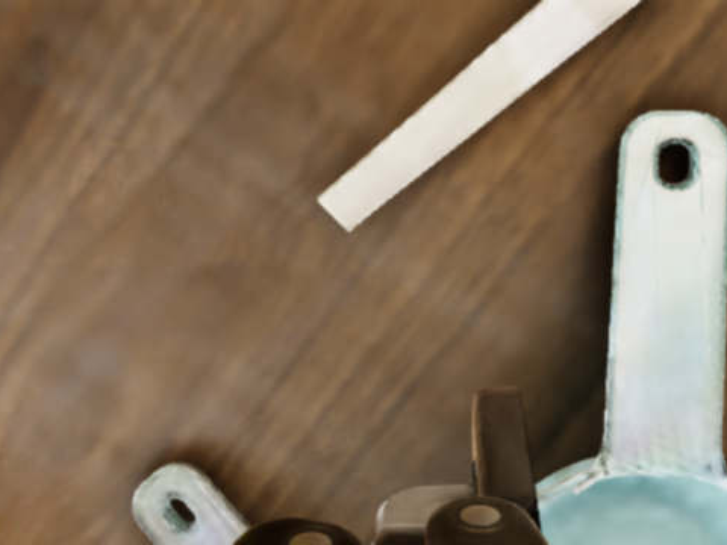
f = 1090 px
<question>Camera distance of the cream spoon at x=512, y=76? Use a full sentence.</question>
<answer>From the look of it, the cream spoon at x=512, y=76 is 8.5 inches from the camera.</answer>
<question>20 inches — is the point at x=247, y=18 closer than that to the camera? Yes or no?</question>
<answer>yes</answer>
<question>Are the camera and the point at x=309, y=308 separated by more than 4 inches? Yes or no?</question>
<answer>yes</answer>
